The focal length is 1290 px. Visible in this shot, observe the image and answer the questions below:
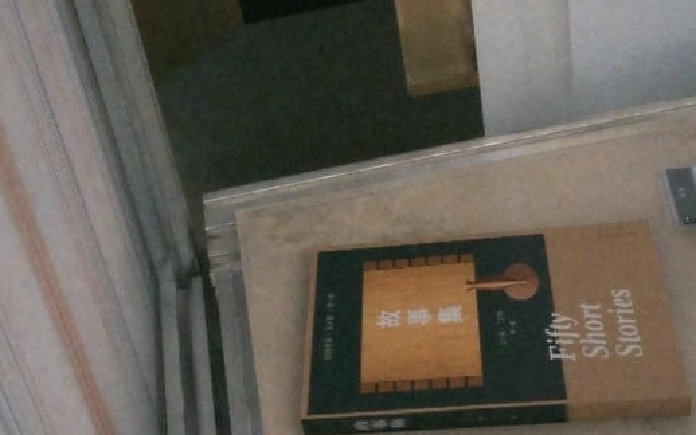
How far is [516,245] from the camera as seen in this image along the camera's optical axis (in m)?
0.770

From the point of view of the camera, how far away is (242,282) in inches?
32.64

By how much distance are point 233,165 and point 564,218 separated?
1477 millimetres

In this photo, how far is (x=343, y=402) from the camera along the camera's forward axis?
0.692 meters

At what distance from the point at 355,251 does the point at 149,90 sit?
16.2cm

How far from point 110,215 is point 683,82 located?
0.438 metres

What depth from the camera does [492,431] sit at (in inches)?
26.86

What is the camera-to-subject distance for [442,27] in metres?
0.912

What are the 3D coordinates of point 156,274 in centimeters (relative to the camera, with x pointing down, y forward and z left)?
(3.9, 88.2, 13.2)

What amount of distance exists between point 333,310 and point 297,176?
17.6 cm

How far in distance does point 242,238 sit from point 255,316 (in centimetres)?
7.5

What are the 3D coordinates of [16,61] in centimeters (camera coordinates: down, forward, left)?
(-7.3, 59.1, 15.5)

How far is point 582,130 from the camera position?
907 mm

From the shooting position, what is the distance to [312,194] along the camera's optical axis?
0.883 metres

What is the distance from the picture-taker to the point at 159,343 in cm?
87.0

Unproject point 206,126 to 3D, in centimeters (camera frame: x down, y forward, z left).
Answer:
(-16.6, 234.6, 26.0)

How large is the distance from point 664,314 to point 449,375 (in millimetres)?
121

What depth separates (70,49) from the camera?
29.32 inches
